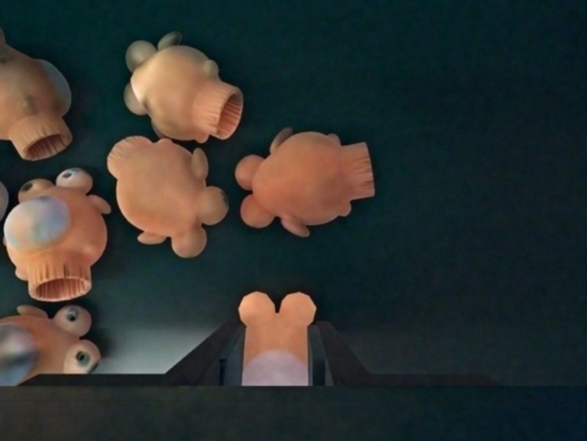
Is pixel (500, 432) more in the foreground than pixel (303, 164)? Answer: Yes
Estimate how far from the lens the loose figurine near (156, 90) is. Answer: About 13.0 centimetres.
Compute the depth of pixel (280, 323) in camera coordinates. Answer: That's 13.1 centimetres.
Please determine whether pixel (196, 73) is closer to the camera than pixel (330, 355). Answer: No
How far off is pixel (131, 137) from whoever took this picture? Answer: I'd say 14.1 centimetres.
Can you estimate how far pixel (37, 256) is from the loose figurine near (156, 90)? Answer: It comes to 6.3 centimetres.
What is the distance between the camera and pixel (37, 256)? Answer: Looks like 12.8 centimetres.
